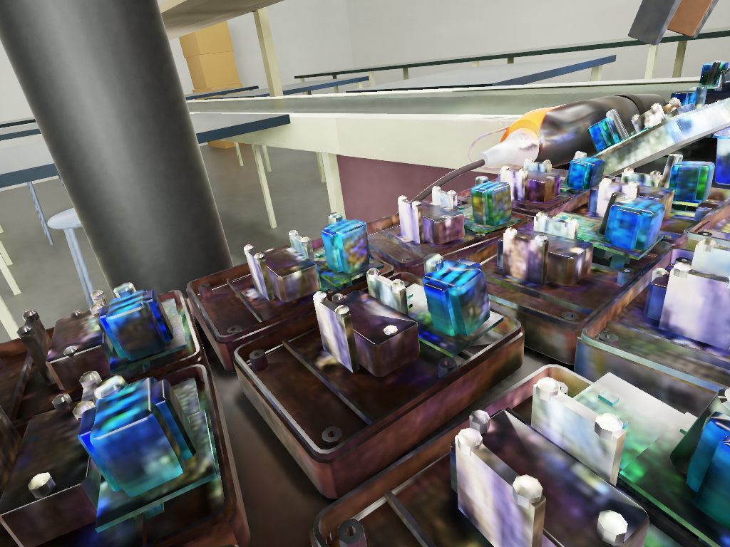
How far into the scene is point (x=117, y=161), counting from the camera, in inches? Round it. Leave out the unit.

18

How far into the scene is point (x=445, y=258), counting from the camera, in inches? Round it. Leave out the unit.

9

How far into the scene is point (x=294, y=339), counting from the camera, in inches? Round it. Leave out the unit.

7

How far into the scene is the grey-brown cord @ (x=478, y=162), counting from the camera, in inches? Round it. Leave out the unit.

15

